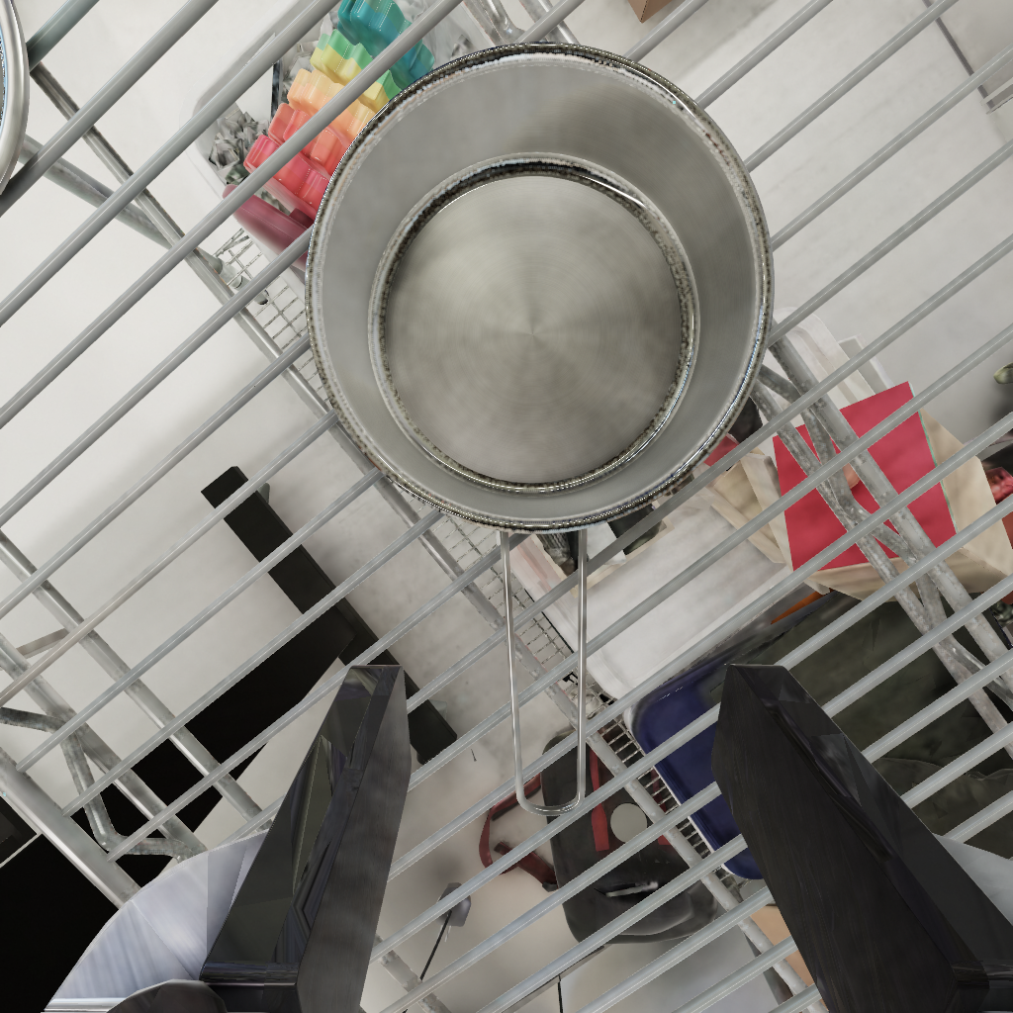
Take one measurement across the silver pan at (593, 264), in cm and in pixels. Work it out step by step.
Real size ≈ 8.8 cm
Opposite edges: (306, 323), (684, 478)
Apparent size = √((684 - 306)² + (478 - 323)²) = 409 px
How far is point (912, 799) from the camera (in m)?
0.142
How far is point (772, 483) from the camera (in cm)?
38.8
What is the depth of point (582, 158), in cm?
11.6
